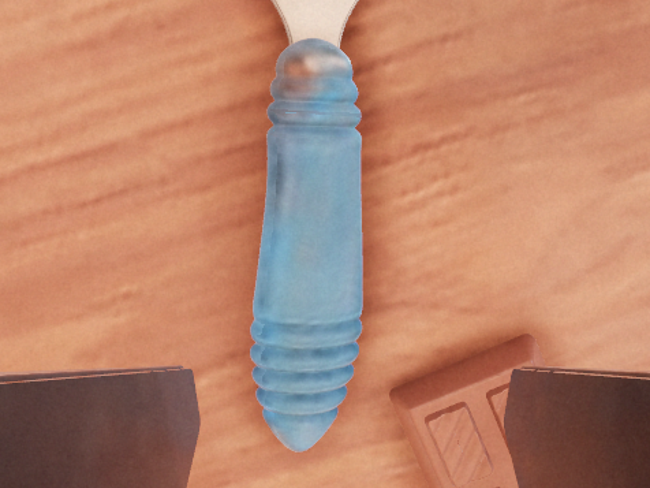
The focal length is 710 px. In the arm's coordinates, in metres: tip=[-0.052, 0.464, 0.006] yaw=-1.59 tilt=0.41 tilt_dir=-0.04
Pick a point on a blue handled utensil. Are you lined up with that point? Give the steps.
Blue handled utensil: at (302, 375)
Going straight down, the gripper lands at: (348, 322)
Error right in the image ≈ -0.009 m
Error up in the image ≈ -0.010 m
Image right, in the arm's axes = (cos(yaw), sin(yaw)) = (cos(-1.59), sin(-1.59)) = (-0.019, -1.000)
Image up, in the arm's axes = (-sin(yaw), cos(yaw)) = (1.000, -0.019)
Move = error right * image right + error up * image up = -0.009 * (-0.019, -1.000) + (-0.010) * (1.000, -0.019) = (-0.010, 0.009) m
Target = tip + move = (-0.052, 0.464) + (-0.010, 0.009) = (-0.062, 0.473) m
Distance to move = sqrt((-0.010)^2 + 0.009^2) = 0.013 m
Lined up (within 0.02 m)? 0.013 < 0.02, so yes
